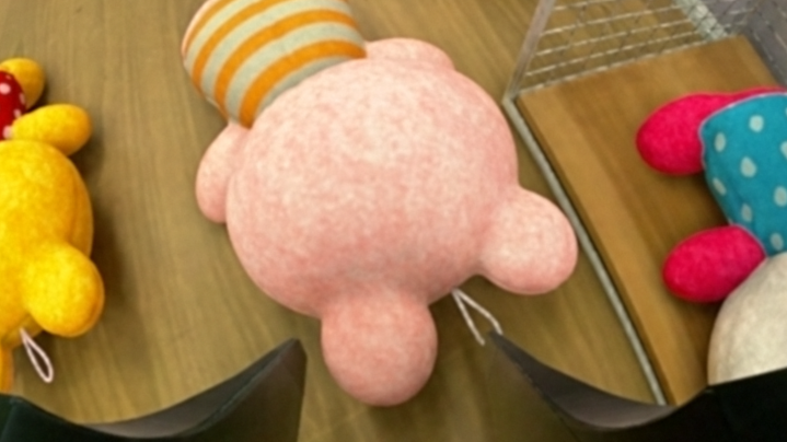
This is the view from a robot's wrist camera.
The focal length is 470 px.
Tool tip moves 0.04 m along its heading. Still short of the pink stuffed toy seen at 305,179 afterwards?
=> nope
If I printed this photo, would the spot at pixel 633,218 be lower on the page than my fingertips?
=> nope
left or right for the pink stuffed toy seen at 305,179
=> left
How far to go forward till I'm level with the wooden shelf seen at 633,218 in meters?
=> 0.061
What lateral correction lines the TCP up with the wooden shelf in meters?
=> right: 0.109
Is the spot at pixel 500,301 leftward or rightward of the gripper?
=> right
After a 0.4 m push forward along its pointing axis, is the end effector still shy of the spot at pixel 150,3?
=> nope
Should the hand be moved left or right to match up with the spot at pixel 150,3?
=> left
